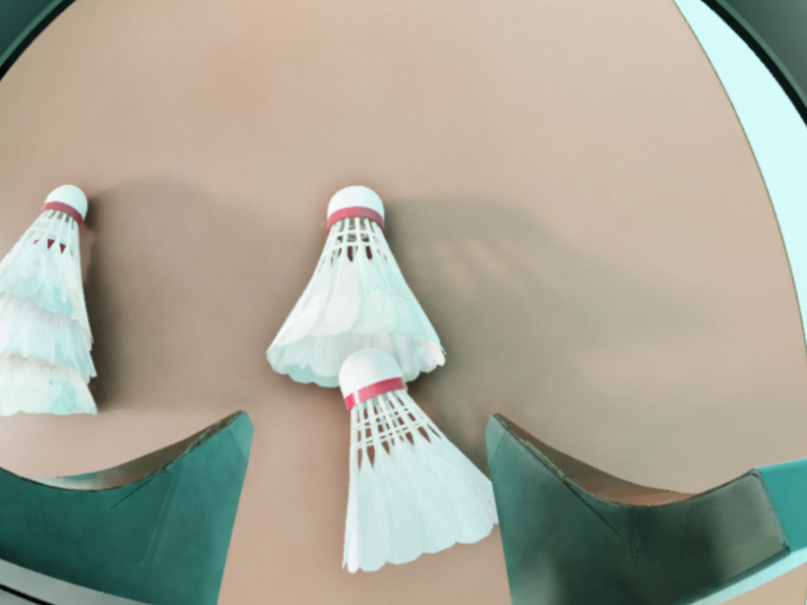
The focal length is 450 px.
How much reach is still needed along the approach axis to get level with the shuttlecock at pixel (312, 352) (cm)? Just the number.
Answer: 3.4
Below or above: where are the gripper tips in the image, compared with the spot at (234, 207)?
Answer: below
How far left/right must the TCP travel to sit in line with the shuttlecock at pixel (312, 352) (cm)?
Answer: left by 2.3
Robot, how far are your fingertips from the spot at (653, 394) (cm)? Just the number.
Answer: 13.5
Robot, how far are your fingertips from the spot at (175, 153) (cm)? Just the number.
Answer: 15.4
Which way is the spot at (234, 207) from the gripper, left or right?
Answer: left
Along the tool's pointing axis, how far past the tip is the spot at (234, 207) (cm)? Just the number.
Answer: 8.8
